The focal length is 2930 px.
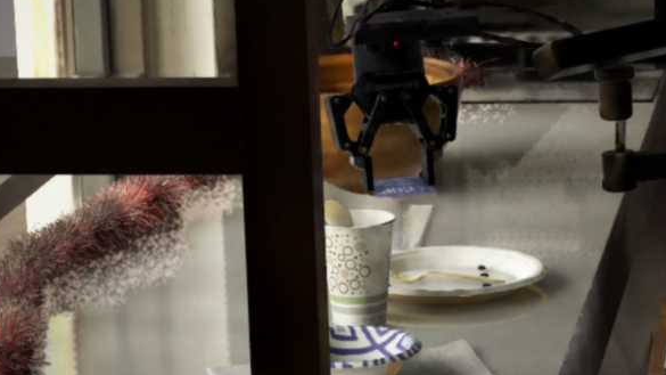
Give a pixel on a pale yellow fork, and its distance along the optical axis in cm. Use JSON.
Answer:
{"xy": [399, 278], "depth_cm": 336.5}

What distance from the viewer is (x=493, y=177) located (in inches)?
154.48

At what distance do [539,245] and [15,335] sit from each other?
29.97 inches

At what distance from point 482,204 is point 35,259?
0.651 m

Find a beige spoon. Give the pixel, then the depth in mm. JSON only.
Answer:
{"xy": [336, 214], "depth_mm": 3149}

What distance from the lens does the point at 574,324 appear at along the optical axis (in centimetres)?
317.3

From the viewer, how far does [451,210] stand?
373.8 cm

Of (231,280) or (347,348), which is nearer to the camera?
(347,348)

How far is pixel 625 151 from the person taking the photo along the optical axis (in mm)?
2794

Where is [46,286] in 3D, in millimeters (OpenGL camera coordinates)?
(-336, -116, -3425)

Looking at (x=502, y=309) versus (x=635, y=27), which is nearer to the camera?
(x=635, y=27)

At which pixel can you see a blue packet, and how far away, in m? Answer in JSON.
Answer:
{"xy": [417, 185], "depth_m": 3.079}

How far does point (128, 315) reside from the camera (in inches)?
129.21

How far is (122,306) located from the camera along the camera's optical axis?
3323 millimetres

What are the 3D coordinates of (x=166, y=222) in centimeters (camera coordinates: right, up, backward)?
(-21.2, -4.5, -372.9)

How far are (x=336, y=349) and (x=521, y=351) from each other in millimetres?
198

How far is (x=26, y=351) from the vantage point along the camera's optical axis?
3.017 meters

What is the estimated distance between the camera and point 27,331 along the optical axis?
3.122 metres

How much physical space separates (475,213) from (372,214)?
19.64 inches
